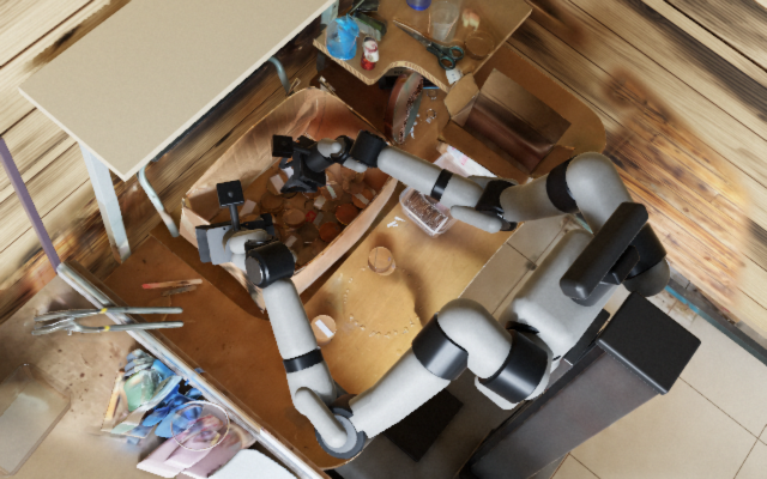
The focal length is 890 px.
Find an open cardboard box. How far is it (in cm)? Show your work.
Pixel: (535, 128)
Opposite edges: (478, 171), (530, 92)
Span in the image = sqrt((530 - 478)^2 + (171 - 92)^2) = 95 px
Actual span: about 19.8 cm
Depth = focal length * actual span / span in the image = 890 * 19.8 / 95 = 185.5 cm
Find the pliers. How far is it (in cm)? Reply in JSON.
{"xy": [41, 327], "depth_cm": 158.3}
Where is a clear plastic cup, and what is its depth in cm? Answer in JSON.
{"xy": [438, 18], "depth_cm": 192.2}
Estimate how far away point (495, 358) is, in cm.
129.4
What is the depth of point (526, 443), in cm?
181.0
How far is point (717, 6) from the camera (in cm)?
186.8
